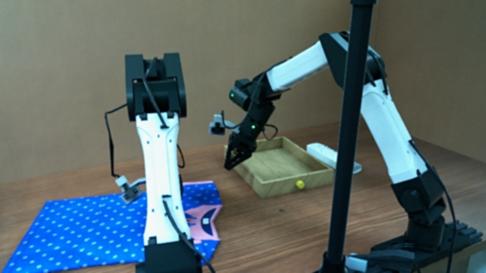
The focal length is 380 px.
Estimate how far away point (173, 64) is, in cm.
63.3
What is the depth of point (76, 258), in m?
0.760
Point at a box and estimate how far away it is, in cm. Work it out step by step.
Location: (272, 163)
Endpoints: (239, 173), (315, 157)
Apparent span = sqrt((315 - 239)^2 + (173 - 157)^2) = 78 px
Physical span: about 23.0 cm
Distance = focal length * physical span / apparent span = 380 * 23.0 / 78 = 112.1 cm
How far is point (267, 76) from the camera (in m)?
0.904
